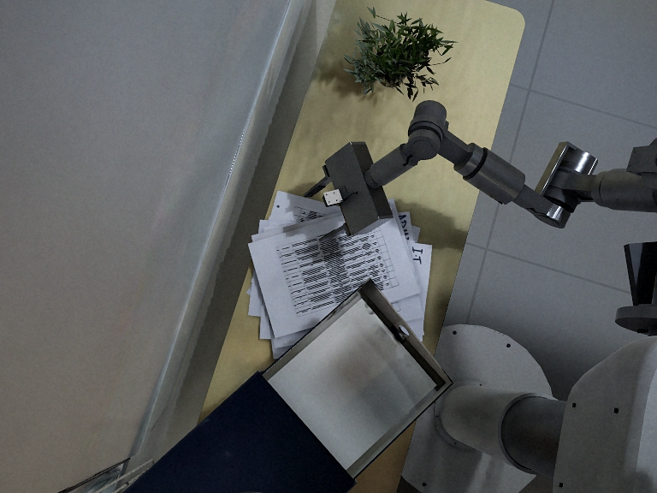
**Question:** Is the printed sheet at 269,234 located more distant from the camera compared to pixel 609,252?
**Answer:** nope

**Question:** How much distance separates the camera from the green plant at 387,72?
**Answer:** approximately 1.45m

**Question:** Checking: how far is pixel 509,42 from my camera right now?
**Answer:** approximately 1.63m

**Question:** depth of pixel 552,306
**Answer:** approximately 2.29m

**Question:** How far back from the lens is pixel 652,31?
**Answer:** approximately 2.48m

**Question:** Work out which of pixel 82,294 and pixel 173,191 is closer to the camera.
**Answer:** pixel 82,294

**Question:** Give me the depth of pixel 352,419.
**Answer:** approximately 1.26m

